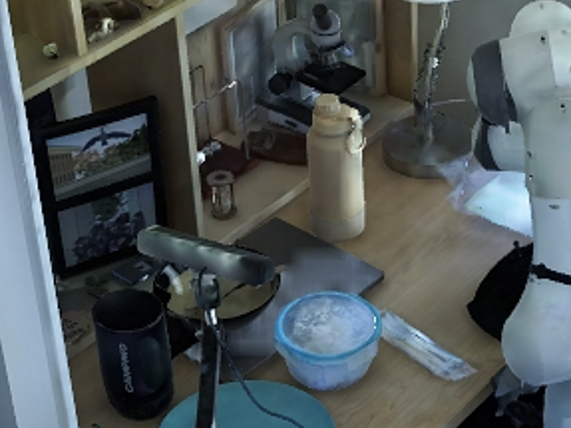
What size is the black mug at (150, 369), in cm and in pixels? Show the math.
Actual size ≈ 19.3 cm
Edge pixels: (138, 288), (157, 415)
Apparent size = √((157 - 138)² + (415 - 288)²) = 128 px
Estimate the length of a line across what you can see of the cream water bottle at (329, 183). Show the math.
Actual size ≈ 9.0 cm
Edge pixels: (308, 185), (361, 182)
Apparent size = √((361 - 308)² + (185 - 182)²) = 53 px
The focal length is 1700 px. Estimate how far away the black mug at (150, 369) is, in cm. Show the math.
Distance = focal length · actual size / apparent size = 1700 · 19.3 / 128 = 256.3 cm
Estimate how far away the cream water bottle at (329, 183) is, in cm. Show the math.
Distance = focal length · actual size / apparent size = 1700 · 9.0 / 53 = 288.7 cm
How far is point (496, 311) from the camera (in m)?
2.751
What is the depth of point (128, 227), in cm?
282.5
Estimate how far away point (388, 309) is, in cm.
278.8
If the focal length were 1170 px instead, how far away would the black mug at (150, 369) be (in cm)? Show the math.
Distance = focal length · actual size / apparent size = 1170 · 19.3 / 128 = 176.4 cm
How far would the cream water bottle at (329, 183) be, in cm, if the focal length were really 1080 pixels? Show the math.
Distance = focal length · actual size / apparent size = 1080 · 9.0 / 53 = 183.4 cm
